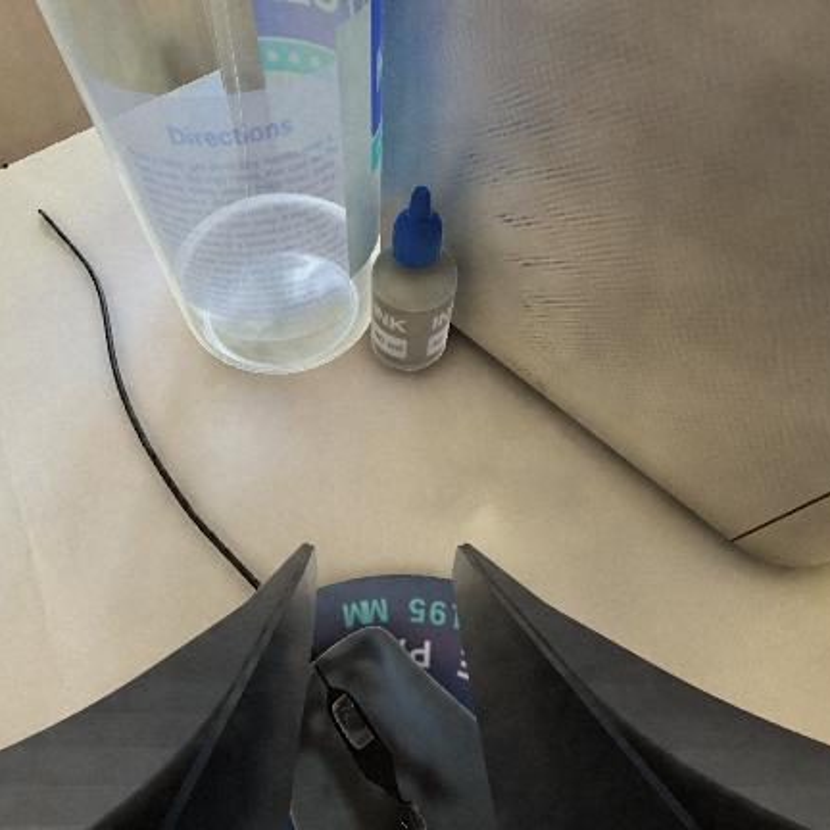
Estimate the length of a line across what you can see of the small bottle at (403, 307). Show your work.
Physical size: about 3.4 cm
Opposite edges: (370, 306), (451, 309)
Size in pixels = sqrt((451 - 370)^2 + (309 - 306)^2) = 81 px
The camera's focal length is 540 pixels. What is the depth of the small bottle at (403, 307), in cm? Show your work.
Distance = focal length * physical size / size in pixels = 540 * 3.4 / 81 = 22.7 cm
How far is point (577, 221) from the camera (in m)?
0.175
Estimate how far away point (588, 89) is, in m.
0.146
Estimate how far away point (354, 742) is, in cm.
15.3
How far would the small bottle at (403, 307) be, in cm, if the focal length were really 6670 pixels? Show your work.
Distance = focal length * physical size / size in pixels = 6670 * 3.4 / 81 = 280.0 cm
